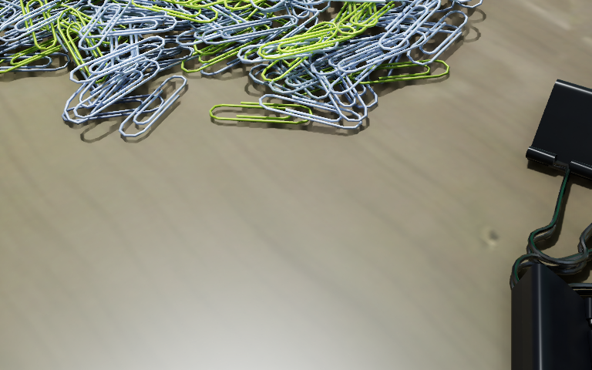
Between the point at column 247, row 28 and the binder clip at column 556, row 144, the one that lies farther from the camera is the point at column 247, row 28.
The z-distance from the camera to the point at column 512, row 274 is 217 mm.
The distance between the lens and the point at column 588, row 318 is 208 mm.
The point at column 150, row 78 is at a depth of 278 mm.
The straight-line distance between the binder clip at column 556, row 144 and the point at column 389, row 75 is 60 mm.
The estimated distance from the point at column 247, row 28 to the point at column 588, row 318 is 149 mm.
